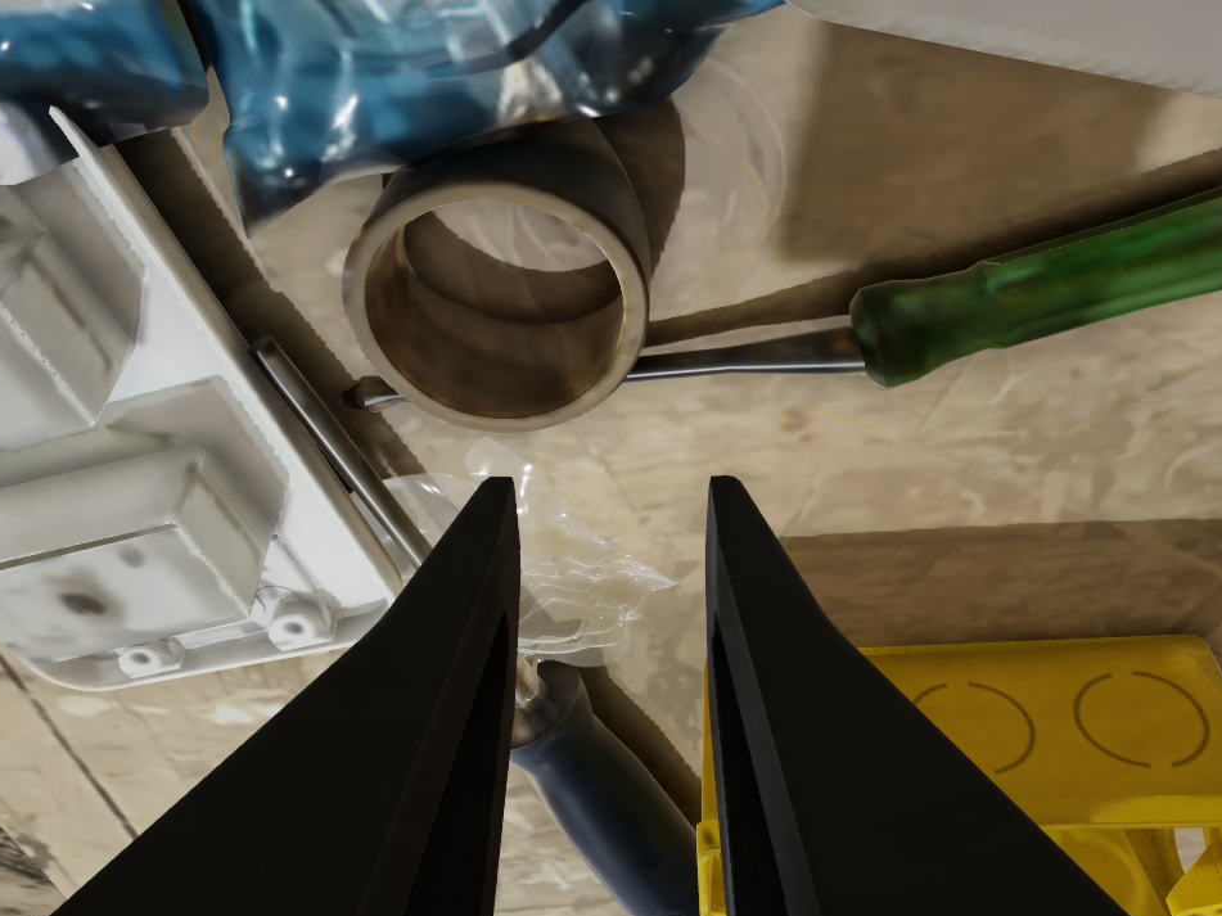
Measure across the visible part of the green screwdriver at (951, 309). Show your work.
True span ≈ 1.3 cm
Opposite edges: (941, 275), (965, 356)
Span in pixels = √((965 − 941)² + (356 − 275)²) = 84 px
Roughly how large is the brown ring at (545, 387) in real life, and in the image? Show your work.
True span ≈ 4.4 cm
Opposite edges: (352, 331), (650, 249)
Span in pixels = √((650 − 352)² + (331 − 249)²) = 309 px
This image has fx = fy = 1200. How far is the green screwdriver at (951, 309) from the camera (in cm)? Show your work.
Distance from the camera = focal length × true span ÷ span in pixels = 1200 × 1.3 ÷ 84 = 18.6 cm
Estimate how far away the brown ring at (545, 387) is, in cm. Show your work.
Distance from the camera = focal length × true span ÷ span in pixels = 1200 × 4.4 ÷ 309 = 17.1 cm
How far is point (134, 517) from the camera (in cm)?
19.2
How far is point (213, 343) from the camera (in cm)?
18.2
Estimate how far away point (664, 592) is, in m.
0.237
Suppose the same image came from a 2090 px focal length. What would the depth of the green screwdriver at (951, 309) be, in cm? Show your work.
Distance from the camera = focal length × true span ÷ span in pixels = 2090 × 1.3 ÷ 84 = 32.3 cm
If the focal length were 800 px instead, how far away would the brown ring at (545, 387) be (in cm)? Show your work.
Distance from the camera = focal length × true span ÷ span in pixels = 800 × 4.4 ÷ 309 = 11.4 cm
